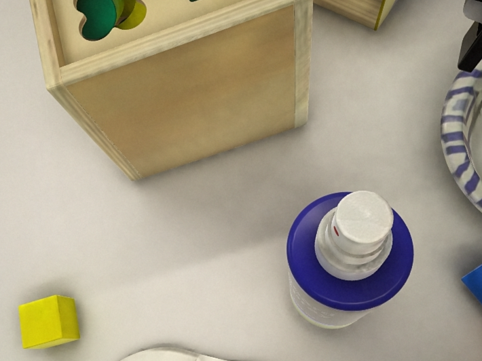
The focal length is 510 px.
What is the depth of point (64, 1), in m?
0.28
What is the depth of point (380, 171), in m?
0.35
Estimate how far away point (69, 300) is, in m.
0.37
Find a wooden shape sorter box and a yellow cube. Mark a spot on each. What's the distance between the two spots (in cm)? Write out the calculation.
Wooden shape sorter box: pixel (171, 114), depth ~ 31.1 cm
Yellow cube: pixel (61, 323), depth ~ 34.4 cm
Offset across the image ~ 15.4 cm
Depth offset = 34.4 - 31.1 = 3.3 cm
Total distance = sqrt(offset across the image**2 + depth offset**2) = sqrt(15.4**2 + 3.3**2) = 15.7 cm
